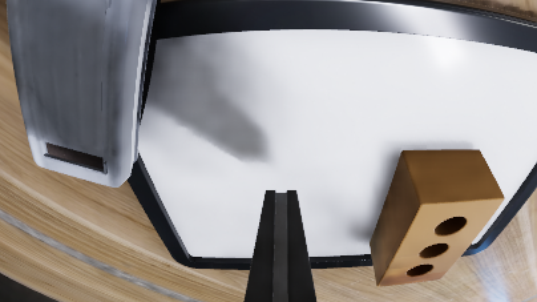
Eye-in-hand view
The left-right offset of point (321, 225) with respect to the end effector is 1.1 in to the right.
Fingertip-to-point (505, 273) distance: 14.6 in.
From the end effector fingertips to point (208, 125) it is 2.2 in.
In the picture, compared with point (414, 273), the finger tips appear higher.
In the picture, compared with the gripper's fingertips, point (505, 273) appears lower.
